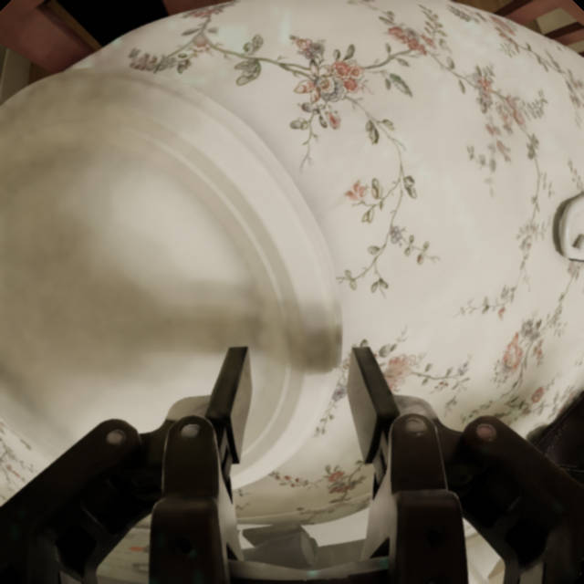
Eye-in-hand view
The distance from the camera to the surface at 130,97 is 66 mm.
Relative to the camera, the surface at 329,36 sits at a depth of 98 mm.
The surface at 357,309 lies at roughly 138 mm from the camera.
The surface at 187,76 appears at a camera distance of 96 mm.
